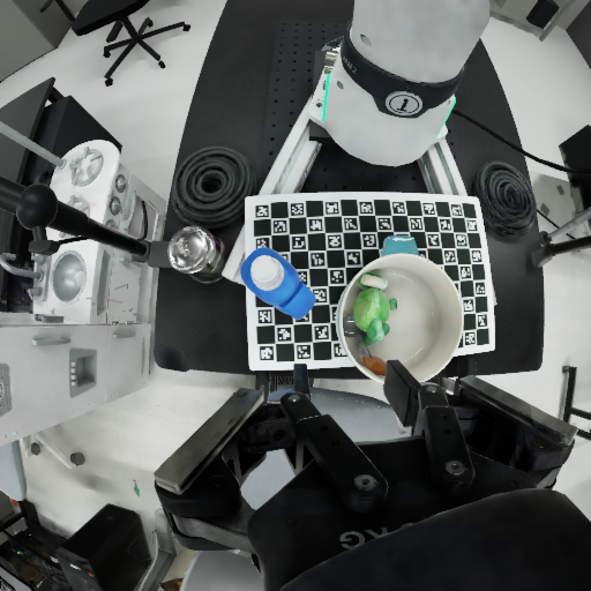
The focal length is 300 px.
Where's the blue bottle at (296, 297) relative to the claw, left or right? Left.
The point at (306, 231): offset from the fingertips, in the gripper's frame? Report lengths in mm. The TCP reaches the point at (306, 231) after a tool-frame translation of 13 millimetres to the left, 87 millimetres up and 186 millimetres forward.
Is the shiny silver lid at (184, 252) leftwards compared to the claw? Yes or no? yes
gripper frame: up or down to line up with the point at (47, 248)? In the gripper's own frame, pointing straight at the point at (47, 248) requires the gripper to move up.
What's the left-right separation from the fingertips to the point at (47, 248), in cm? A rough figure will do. For the point at (47, 248): 22 centimetres to the left.
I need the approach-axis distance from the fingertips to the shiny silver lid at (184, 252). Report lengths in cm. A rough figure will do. 17 centimetres or so.
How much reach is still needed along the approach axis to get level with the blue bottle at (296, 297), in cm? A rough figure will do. 8 centimetres or so.
